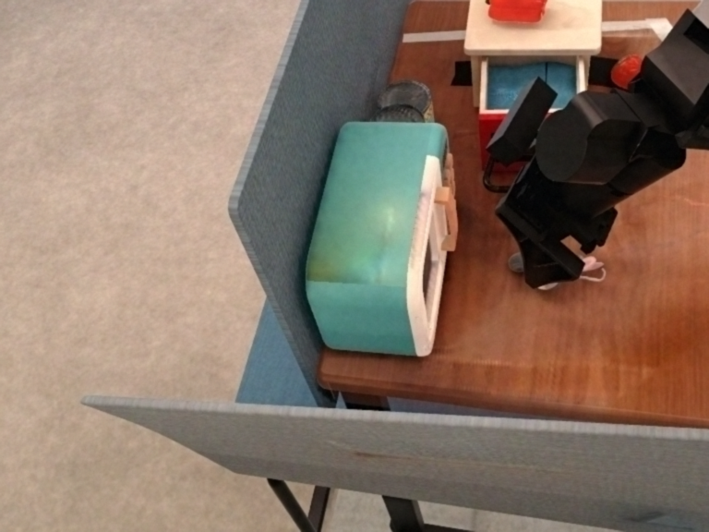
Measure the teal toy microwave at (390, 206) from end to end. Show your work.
Real span: about 23.3 cm
Endpoints: (358, 350), (410, 122)
Span in the image = sqrt((410 - 358)^2 + (350 - 122)^2) = 234 px
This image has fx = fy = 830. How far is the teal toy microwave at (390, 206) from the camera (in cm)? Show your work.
Depth = focal length * real span / span in the image = 830 * 23.3 / 234 = 82.6 cm
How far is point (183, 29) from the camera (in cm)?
228.7
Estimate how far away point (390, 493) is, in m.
1.024
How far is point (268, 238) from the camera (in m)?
0.701
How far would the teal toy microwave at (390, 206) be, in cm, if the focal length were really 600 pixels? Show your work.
Depth = focal length * real span / span in the image = 600 * 23.3 / 234 = 59.7 cm
